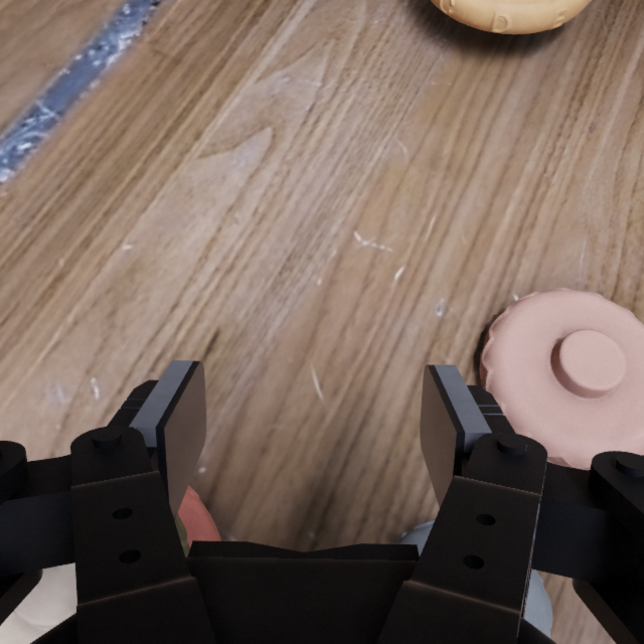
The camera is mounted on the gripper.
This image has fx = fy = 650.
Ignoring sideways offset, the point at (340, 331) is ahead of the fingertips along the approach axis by 12.0 centimetres.
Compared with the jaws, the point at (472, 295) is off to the right.
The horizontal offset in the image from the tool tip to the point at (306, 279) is 0.6 centimetres to the left.
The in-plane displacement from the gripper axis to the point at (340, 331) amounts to 0.9 centimetres to the right and 2.3 centimetres down.
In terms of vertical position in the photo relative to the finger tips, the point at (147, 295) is further up.
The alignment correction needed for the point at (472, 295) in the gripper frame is 6.8 centimetres to the right and 1.1 centimetres down.
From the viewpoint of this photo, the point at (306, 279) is 28.6 centimetres away.
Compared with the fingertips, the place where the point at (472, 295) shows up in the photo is higher.
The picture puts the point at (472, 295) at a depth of 28.6 centimetres.
